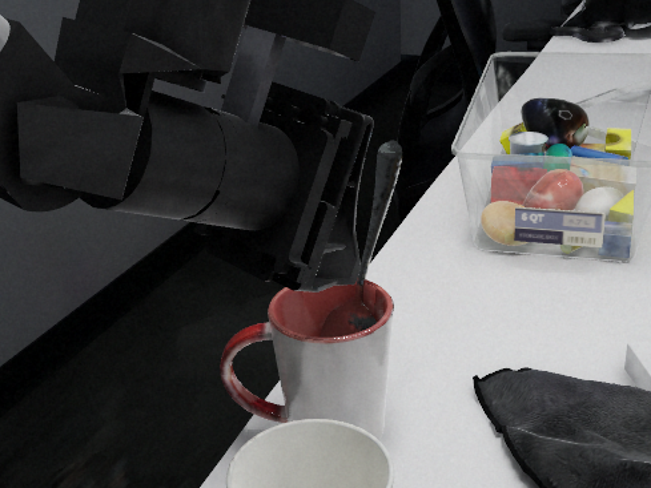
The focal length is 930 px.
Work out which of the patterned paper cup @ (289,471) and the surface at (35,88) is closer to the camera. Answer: The surface at (35,88).
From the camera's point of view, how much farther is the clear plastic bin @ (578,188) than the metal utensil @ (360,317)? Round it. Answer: 18 cm.
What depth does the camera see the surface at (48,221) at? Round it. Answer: 202 cm.
